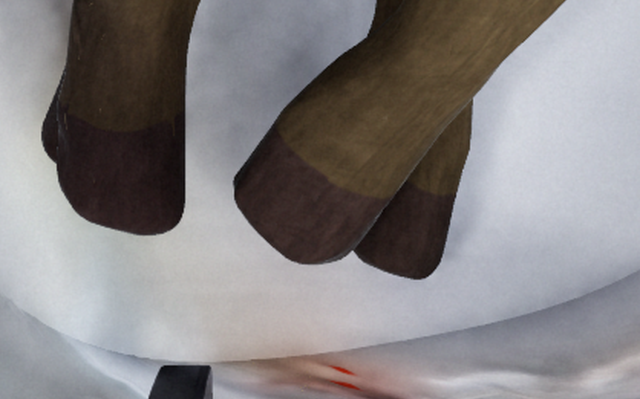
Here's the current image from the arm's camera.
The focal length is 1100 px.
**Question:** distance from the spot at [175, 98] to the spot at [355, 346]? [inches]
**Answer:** 3.6in

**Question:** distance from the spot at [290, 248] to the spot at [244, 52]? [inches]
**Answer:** 2.1in

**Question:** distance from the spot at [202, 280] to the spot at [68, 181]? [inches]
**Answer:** 2.5in

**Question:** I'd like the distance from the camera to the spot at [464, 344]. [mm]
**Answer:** 277mm

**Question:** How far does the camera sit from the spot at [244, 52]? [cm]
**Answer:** 27.4cm

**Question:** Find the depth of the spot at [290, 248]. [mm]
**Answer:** 252mm

